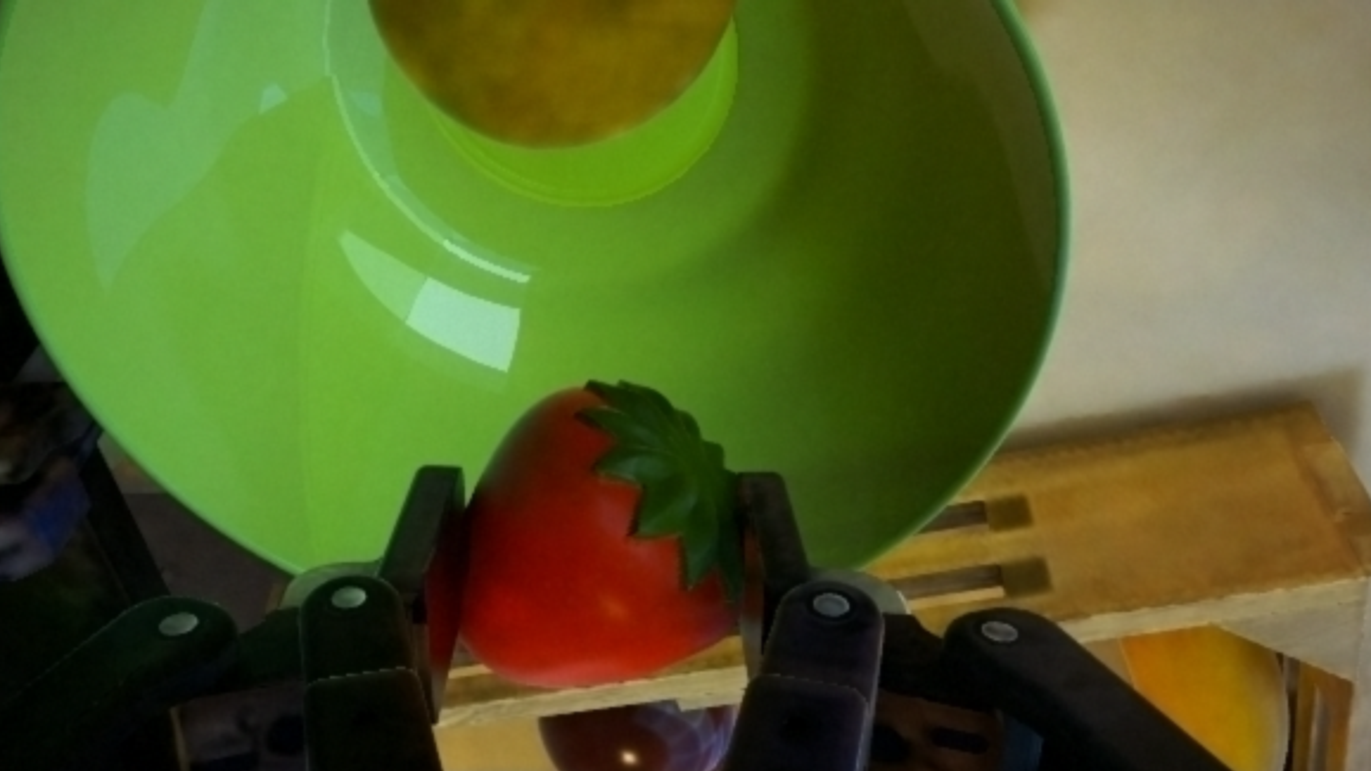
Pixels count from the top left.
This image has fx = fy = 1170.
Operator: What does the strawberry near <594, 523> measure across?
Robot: 4.1 cm
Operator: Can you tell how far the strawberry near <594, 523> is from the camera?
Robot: 15.6 cm
